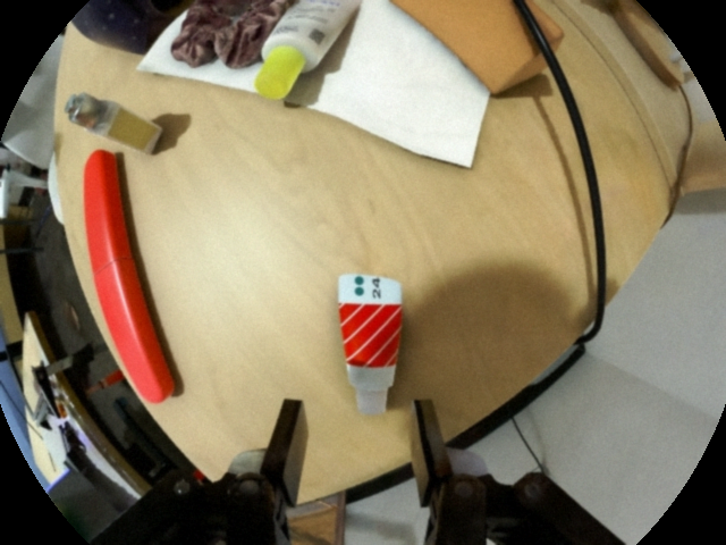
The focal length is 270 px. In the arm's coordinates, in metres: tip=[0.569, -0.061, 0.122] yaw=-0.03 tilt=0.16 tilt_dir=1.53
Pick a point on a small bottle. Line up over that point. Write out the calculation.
Small bottle: at (119, 130)
Spot straight below the gripper: (359, 378)
Offset right in the image ≈ -0.150 m
Offset up in the image ≈ 0.146 m
Image right, in the arm's axes = (cos(yaw), sin(yaw)) = (cos(-0.03), sin(-0.03)) = (1.000, -0.030)
Image up, in the arm's axes = (-sin(yaw), cos(yaw)) = (0.030, 1.000)
Move = offset right × image right + offset up × image up = -0.150 × (1.000, -0.030) + 0.146 × (0.030, 1.000) = (-0.146, 0.150) m
New position = tip + move = (0.569, -0.061) + (-0.146, 0.150) = (0.423, 0.089) m
Length of the move = √((-0.146)² + 0.150²) = 0.209 m
Lined up before moving (within 0.02 m)? 0.209 ≥ 0.02, so no
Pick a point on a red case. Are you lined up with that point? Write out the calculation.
Red case: at (107, 226)
Spot straight below the gripper: (359, 378)
Offset right in the image ≈ -0.178 m
Offset up in the image ≈ 0.087 m
Image right, in the arm's axes = (cos(yaw), sin(yaw)) = (cos(-0.03), sin(-0.03)) = (1.000, -0.030)
Image up, in the arm's axes = (-sin(yaw), cos(yaw)) = (0.030, 1.000)
Move = offset right × image right + offset up × image up = -0.178 × (1.000, -0.030) + 0.087 × (0.030, 1.000) = (-0.175, 0.092) m
New position = tip + move = (0.569, -0.061) + (-0.175, 0.092) = (0.394, 0.031) m
Length of the move = √((-0.175)² + 0.092²) = 0.198 m
Lined up (within 0.02 m)? 0.198 ≥ 0.02, so no
